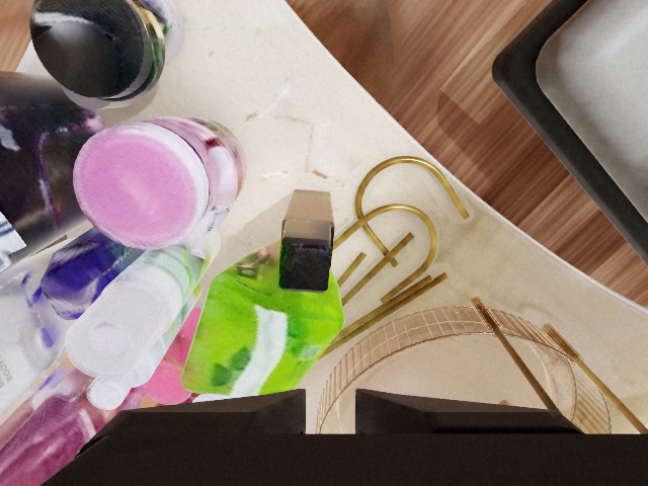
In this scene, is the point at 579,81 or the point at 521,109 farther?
the point at 521,109

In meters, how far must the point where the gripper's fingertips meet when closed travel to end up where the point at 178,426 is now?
0.083

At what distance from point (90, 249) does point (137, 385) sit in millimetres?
88

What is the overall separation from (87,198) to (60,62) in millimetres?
84

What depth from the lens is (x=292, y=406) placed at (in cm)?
8.3

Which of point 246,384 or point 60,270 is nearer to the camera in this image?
point 60,270

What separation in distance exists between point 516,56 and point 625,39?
0.106 m

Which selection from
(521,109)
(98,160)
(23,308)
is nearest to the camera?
(98,160)

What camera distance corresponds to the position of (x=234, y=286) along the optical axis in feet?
0.800

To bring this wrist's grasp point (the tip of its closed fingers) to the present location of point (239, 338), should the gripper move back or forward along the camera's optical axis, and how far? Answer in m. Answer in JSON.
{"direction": "forward", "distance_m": 0.129}

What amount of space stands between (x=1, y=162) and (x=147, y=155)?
69mm

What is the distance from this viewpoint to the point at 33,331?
0.736 ft

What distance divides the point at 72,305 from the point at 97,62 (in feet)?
0.438

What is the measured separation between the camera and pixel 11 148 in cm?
20.0

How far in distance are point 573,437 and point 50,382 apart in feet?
1.250

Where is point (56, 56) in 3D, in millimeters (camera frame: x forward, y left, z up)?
(219, 147, 103)

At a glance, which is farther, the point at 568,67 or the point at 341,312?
the point at 568,67

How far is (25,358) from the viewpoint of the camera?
0.220 metres

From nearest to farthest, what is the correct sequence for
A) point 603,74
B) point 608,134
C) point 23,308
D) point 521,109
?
1. point 23,308
2. point 603,74
3. point 608,134
4. point 521,109

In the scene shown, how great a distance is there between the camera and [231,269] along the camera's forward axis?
0.834 feet

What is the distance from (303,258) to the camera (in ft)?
0.692

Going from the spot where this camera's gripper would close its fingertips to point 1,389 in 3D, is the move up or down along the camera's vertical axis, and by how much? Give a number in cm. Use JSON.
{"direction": "down", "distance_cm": 2.5}

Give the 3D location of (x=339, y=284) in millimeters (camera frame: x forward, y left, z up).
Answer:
(334, -13, -34)

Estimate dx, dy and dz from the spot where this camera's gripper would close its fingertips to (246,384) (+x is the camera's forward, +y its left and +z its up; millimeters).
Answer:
(146, 54, -44)

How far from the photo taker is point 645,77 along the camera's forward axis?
36.2 centimetres

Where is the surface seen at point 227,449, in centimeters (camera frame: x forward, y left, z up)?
(4.3, 1.0, -2.2)

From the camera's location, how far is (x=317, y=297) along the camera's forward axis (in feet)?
0.875
